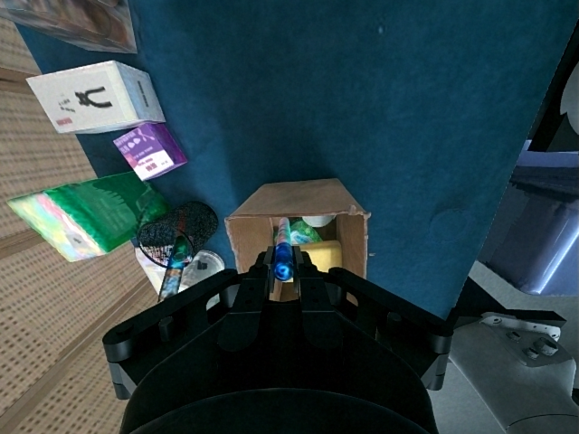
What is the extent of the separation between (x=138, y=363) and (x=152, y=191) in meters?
0.343

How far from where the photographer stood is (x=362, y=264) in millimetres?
188

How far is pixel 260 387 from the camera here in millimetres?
49

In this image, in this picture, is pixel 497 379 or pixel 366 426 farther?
pixel 497 379

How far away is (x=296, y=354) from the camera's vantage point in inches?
2.26

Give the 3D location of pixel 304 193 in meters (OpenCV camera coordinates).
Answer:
(0.019, -0.030, 0.230)

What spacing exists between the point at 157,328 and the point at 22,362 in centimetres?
112.7

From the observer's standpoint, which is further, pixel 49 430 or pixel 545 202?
pixel 49 430

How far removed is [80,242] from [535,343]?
2.566 ft

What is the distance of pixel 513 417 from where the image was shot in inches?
11.42

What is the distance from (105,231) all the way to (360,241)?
323 millimetres

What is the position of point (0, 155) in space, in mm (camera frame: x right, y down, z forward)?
(-918, -194, 568)

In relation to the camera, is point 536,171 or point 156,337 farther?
point 536,171

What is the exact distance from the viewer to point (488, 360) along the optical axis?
0.341 m

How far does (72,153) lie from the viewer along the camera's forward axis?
0.745 meters

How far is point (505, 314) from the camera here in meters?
0.381

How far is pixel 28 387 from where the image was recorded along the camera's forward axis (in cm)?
62.9
